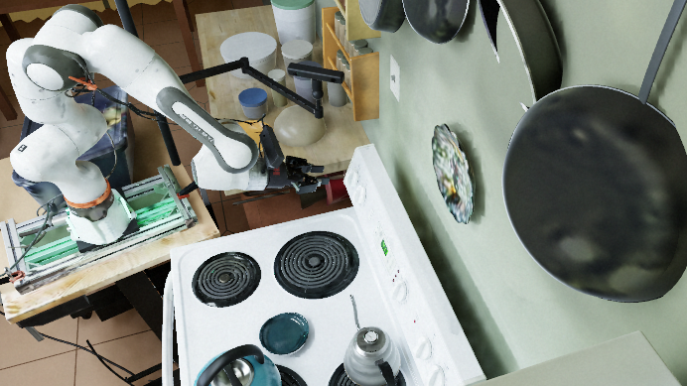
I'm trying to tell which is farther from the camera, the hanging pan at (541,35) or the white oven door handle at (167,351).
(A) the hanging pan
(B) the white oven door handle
(B) the white oven door handle

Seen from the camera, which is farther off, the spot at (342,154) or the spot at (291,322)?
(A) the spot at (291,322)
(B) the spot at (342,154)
(B) the spot at (342,154)

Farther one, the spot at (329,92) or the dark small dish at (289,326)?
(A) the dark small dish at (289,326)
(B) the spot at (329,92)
(B) the spot at (329,92)

